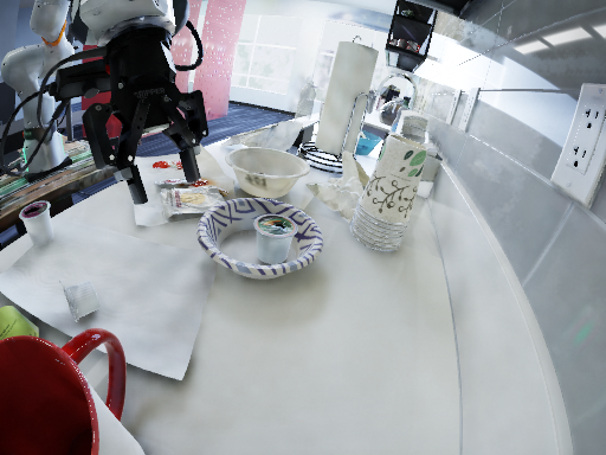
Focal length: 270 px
Which is closest to the camera between the paper towel roll at (352, 76) and the small white container at (43, 235)? Answer in a sentence. The closer one is the small white container.
From where the camera sits, does pixel (463, 454) lie nearer than the upturned paper cup at (381, 193)? True or false? True
Camera-to-pixel (75, 320) range? Answer in a sentence. I'd say 17.2cm.
What's the depth of pixel (237, 359) in this frame? Tell me briefly. About 20.5cm.
If I'm looking through this camera, how far away is pixel (11, 180)? Tell me briefly. 48.7cm, roughly.
